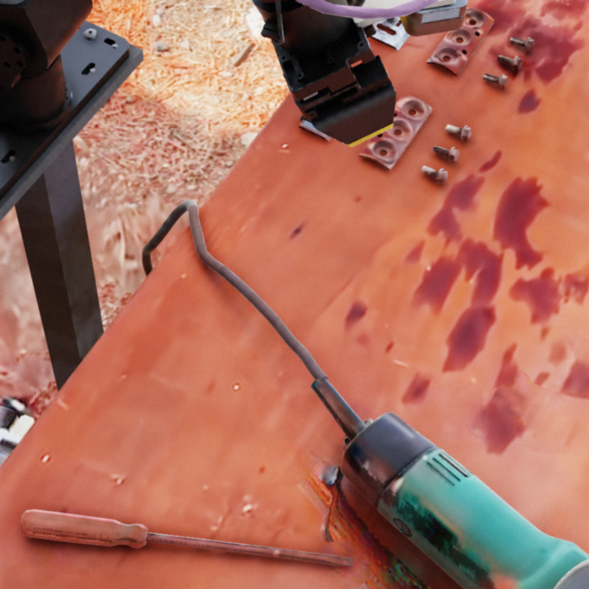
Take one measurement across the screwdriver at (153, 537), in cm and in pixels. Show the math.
Physical size ≈ 22.5 cm
Edge pixels: (20, 521), (352, 563)
Size in pixels = sqrt((352 - 20)^2 + (563 - 521)^2) = 335 px
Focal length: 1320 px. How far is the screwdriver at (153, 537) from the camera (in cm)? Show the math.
Depth = focal length * physical size / size in pixels = 1320 * 22.5 / 335 = 88.7 cm
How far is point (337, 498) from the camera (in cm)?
92.6
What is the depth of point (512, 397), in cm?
97.9
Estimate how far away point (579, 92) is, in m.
1.15
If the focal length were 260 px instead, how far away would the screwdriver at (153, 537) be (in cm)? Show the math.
Depth = focal length * physical size / size in pixels = 260 * 22.5 / 335 = 17.5 cm
